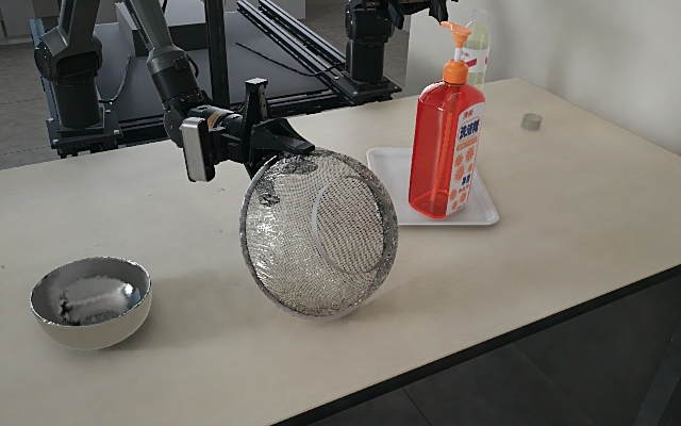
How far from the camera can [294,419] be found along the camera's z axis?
0.65m

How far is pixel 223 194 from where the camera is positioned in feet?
3.31

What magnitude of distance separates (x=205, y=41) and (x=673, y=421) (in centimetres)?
144.3

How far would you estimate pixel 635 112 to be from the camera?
1.25 meters

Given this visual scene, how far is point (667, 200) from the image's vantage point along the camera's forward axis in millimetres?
1037

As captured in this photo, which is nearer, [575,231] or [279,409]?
[279,409]

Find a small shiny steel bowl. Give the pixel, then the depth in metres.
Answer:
(96, 312), 0.760 metres

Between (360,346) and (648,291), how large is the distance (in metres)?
0.88

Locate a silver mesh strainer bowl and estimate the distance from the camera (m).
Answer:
(318,315), 0.746 m

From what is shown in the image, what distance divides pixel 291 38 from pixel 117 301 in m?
1.05

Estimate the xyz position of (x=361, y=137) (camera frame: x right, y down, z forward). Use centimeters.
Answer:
(4.1, -14.8, 120.4)

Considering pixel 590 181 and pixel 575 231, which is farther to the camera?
pixel 590 181

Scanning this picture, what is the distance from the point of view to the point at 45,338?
725 mm

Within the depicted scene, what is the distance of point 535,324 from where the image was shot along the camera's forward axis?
0.78 meters

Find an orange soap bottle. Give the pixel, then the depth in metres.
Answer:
(436, 187), 0.922 metres

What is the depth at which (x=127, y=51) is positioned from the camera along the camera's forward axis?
1.58 m

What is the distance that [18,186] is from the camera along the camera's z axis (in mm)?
1010

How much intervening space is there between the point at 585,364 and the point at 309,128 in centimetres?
93.9

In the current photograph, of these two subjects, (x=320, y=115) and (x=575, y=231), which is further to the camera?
(x=320, y=115)

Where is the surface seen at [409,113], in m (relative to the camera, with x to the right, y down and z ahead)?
(0.148, -0.214, 1.312)
